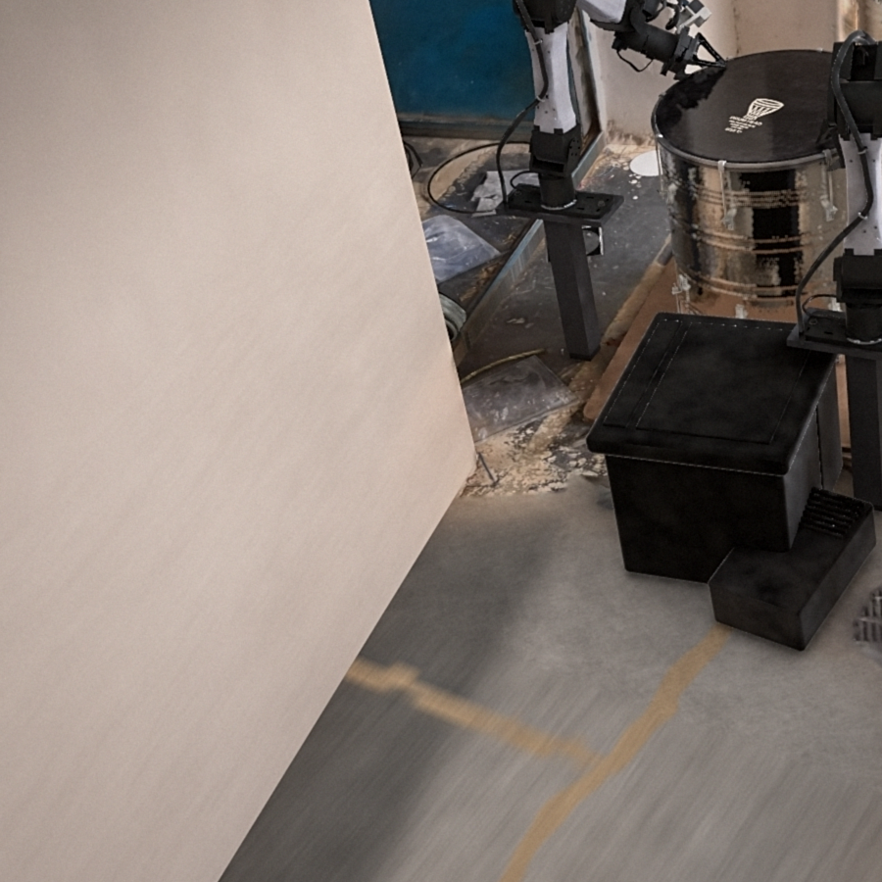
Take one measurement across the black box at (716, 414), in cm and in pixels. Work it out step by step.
Actual span ≈ 44.5 cm
Edges: (702, 584), (725, 316)
Apparent span = √((725 - 702)² + (584 - 316)²) = 269 px
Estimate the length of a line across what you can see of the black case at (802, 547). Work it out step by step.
Actual span ≈ 27.3 cm
Edges: (745, 632), (839, 494)
Apparent span = √((839 - 745)² + (632 - 494)²) = 167 px
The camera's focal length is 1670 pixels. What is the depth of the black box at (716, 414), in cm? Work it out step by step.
Distance = focal length · actual span / apparent span = 1670 · 44.5 / 269 = 276.3 cm
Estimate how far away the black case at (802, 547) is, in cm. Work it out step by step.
Distance = focal length · actual span / apparent span = 1670 · 27.3 / 167 = 273.0 cm
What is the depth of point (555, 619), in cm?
272.8
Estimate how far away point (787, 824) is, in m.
2.325
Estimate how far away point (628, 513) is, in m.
2.687
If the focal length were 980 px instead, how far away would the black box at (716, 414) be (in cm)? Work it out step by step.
Distance = focal length · actual span / apparent span = 980 · 44.5 / 269 = 162.1 cm
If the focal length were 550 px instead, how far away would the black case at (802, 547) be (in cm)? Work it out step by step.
Distance = focal length · actual span / apparent span = 550 · 27.3 / 167 = 89.9 cm
